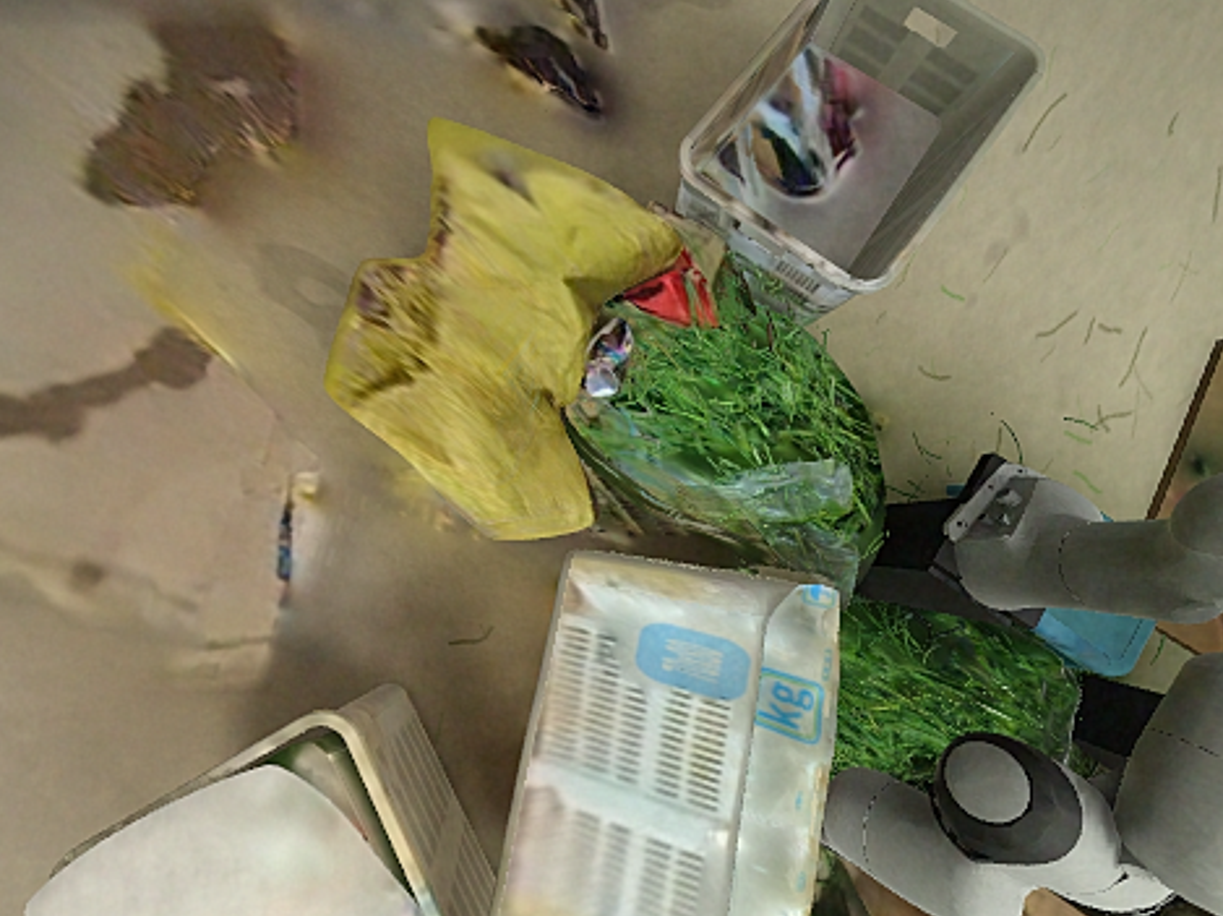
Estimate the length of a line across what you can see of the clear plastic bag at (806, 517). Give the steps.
Actual size ≈ 17.1 cm
Opposite edges: (774, 550), (852, 472)
Apparent size = sqrt((852 - 774)^2 + (550 - 472)^2) = 110 px
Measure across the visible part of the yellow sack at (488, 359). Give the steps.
Actual size ≈ 67.4 cm
Opposite edges: (444, 498), (552, 158)
Apparent size = sqrt((552 - 444)^2 + (498 - 158)^2) = 357 px
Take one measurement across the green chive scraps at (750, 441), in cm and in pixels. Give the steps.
Actual size ≈ 48.4 cm
Opposite edges: (688, 529), (830, 331)
Apparent size = sqrt((830 - 688)^2 + (529 - 331)^2) = 244 px
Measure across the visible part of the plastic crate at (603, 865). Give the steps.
Actual size ≈ 28.5 cm
Opposite edges: (516, 783), (737, 830)
Apparent size = sqrt((737 - 516)^2 + (830 - 783)^2) = 226 px
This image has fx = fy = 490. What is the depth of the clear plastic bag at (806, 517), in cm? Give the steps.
Depth = focal length * actual size / apparent size = 490 * 17.1 / 110 = 76.2 cm
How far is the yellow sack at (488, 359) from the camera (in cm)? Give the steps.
Depth = focal length * actual size / apparent size = 490 * 67.4 / 357 = 92.5 cm
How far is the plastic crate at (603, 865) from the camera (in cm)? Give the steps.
Depth = focal length * actual size / apparent size = 490 * 28.5 / 226 = 61.8 cm
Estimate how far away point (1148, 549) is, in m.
0.502
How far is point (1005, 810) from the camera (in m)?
0.430
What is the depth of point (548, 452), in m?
0.813
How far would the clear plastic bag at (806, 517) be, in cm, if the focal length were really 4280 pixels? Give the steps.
Depth = focal length * actual size / apparent size = 4280 * 17.1 / 110 = 665.3 cm
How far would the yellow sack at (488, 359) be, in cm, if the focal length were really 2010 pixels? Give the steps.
Depth = focal length * actual size / apparent size = 2010 * 67.4 / 357 = 379.5 cm
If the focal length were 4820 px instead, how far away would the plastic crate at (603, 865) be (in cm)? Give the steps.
Depth = focal length * actual size / apparent size = 4820 * 28.5 / 226 = 607.8 cm
